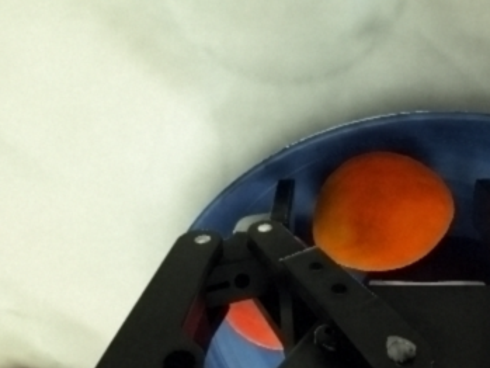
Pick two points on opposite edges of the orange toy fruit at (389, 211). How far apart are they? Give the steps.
Physical size ≈ 5.5 cm
Edge pixels: (314, 211), (453, 211)
Apparent size = 453 - 314 = 139 px
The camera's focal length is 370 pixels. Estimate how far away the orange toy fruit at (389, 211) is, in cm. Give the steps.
Depth = focal length × physical size / apparent size = 370 × 5.5 / 139 = 14.6 cm
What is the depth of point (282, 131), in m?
0.181
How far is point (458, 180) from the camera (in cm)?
17.8
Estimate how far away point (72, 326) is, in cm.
23.0
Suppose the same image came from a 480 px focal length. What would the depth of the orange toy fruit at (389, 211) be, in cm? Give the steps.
Depth = focal length × physical size / apparent size = 480 × 5.5 / 139 = 19.0 cm
